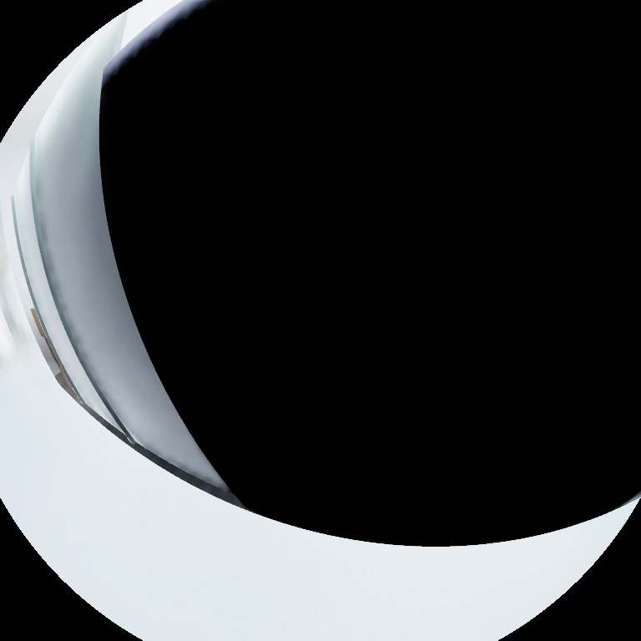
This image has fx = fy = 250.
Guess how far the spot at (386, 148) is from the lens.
199 millimetres.
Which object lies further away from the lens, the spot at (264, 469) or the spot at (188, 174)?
The spot at (264, 469).
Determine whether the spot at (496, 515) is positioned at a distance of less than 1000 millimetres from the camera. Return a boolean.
True
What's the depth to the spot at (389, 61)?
149 millimetres.
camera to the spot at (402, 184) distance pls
213 millimetres.
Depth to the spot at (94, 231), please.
446 millimetres.
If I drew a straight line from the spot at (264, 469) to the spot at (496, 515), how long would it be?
667 millimetres.
